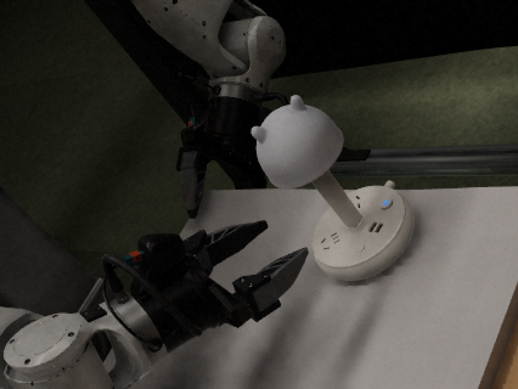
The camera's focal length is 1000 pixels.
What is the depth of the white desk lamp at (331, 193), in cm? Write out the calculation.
Real span ≈ 20.6 cm
Edges: (269, 114), (389, 266)
Span in pixels = √((389 − 269)² + (266 − 114)²) = 194 px
Depth = focal length × real span ÷ span in pixels = 1000 × 20.6 ÷ 194 = 106.2 cm
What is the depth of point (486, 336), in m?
0.94
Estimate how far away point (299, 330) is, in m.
1.07
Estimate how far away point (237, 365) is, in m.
1.08
